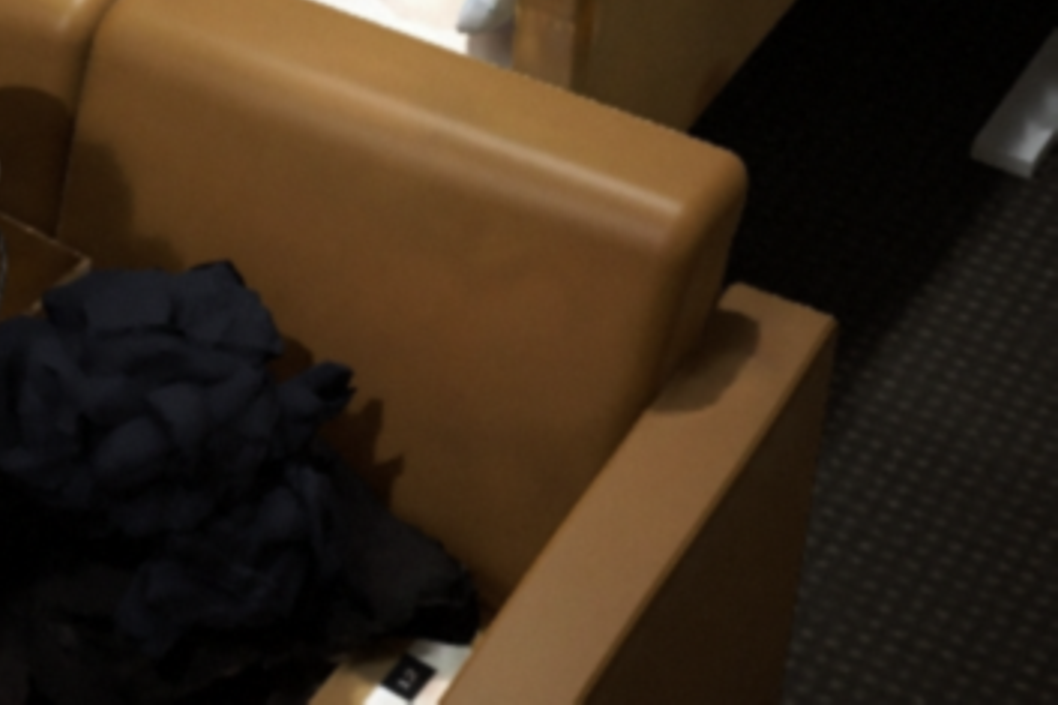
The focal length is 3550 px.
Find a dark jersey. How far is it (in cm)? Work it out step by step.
Position in the image: (232, 529)
Edges: (45, 318), (344, 608)
Apparent size = sqrt((344 - 45)^2 + (608 - 318)^2) = 417 px
Actual size ≈ 35.9 cm
Distance from the camera = focal length * actual size / apparent size = 3550 * 35.9 / 417 = 305.6 cm
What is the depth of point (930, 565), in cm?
386.2
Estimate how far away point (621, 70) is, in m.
3.53
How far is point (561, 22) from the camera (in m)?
3.30
